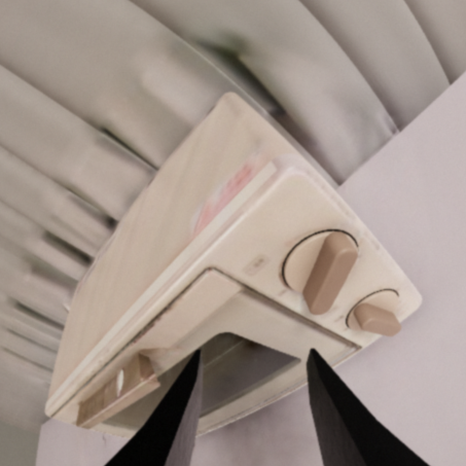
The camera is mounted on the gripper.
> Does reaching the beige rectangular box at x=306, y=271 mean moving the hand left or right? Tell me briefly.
For the beige rectangular box, it's right.
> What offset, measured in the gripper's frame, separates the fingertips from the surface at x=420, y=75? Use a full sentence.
Move 237 millimeters to the right, 131 millimeters up and 299 millimeters forward.
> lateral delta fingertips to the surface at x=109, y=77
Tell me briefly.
That's 147 millimeters to the left.
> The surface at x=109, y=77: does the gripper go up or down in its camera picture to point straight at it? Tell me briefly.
Up, in its own frame.
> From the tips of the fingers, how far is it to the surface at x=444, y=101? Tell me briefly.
About 409 millimeters from the surface at x=444, y=101.
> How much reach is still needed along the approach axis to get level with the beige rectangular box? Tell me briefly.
54 millimeters from the fingertips.
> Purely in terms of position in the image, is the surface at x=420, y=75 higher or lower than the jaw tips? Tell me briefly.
The surface at x=420, y=75 is higher in the image.
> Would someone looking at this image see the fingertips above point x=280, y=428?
Yes.
